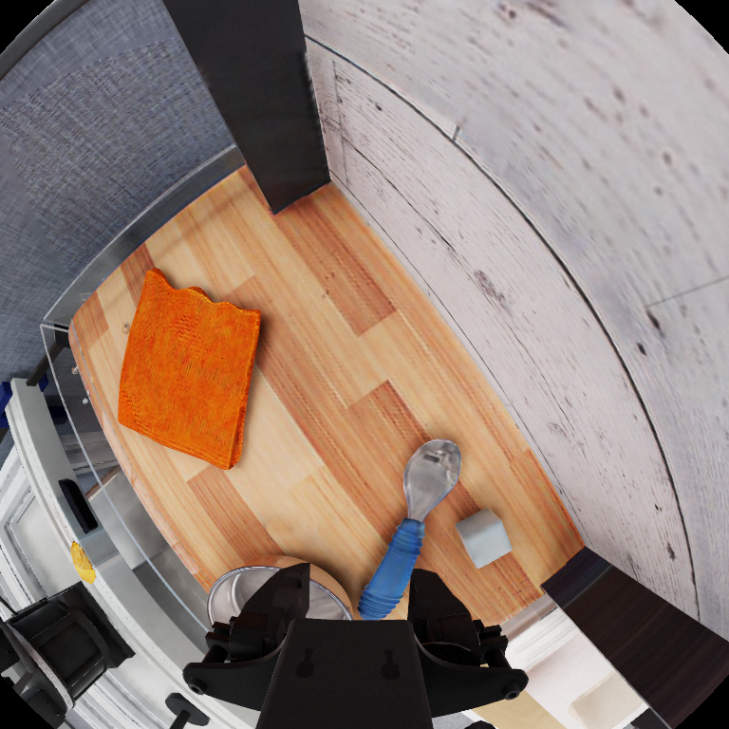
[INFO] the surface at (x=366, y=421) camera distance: 19.4 cm
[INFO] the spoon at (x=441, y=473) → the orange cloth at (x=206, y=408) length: 15.0 cm
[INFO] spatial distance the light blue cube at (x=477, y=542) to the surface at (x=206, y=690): 15.4 cm
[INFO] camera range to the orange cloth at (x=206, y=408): 18.9 cm
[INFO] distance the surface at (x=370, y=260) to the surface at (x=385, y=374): 7.3 cm
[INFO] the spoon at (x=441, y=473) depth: 18.8 cm
